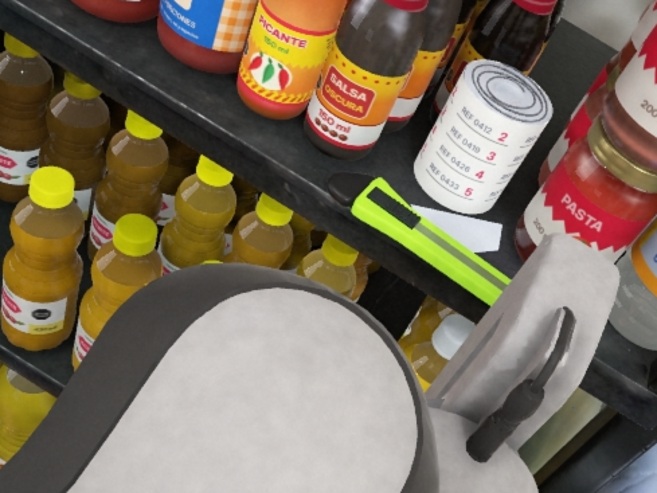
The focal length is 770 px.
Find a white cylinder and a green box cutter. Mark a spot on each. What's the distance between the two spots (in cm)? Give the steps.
White cylinder: pixel (491, 135), depth ≈ 43.9 cm
Green box cutter: pixel (366, 191), depth ≈ 44.7 cm
Gap in the image plane ≈ 7.8 cm
Depth gap = 44.7 - 43.9 = 0.8 cm
Total distance = √(gap in the image plane² + depth gap²) = √(7.8² + 0.8²) = 7.8 cm
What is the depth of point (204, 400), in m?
0.169
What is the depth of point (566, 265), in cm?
31.7
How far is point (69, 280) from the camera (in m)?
0.657
